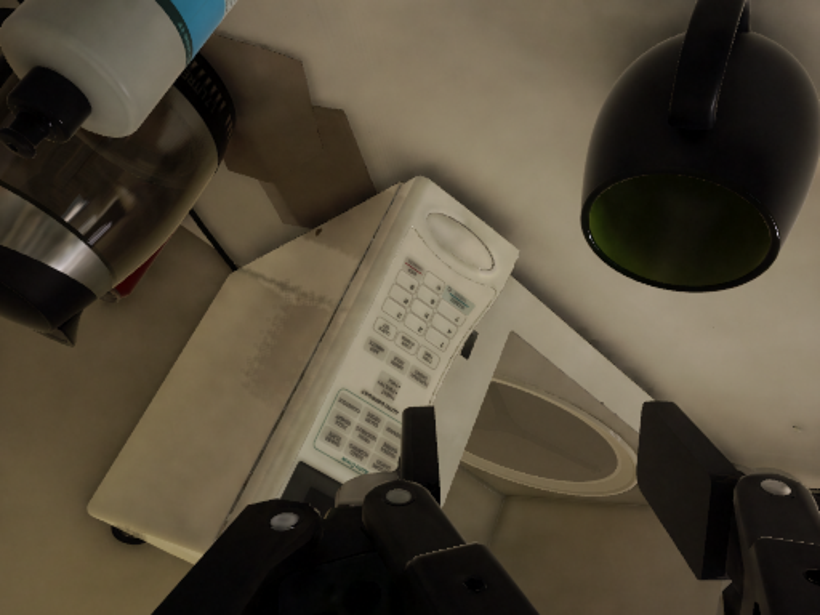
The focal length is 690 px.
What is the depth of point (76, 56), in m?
0.269
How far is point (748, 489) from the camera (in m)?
0.114
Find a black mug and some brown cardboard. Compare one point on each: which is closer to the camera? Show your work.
Black mug: at (659, 176), depth ~ 39.5 cm
Brown cardboard: at (257, 96), depth ~ 53.4 cm
Comparison: 39.5 < 53.4
Closer to the camera: black mug
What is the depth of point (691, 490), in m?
0.133
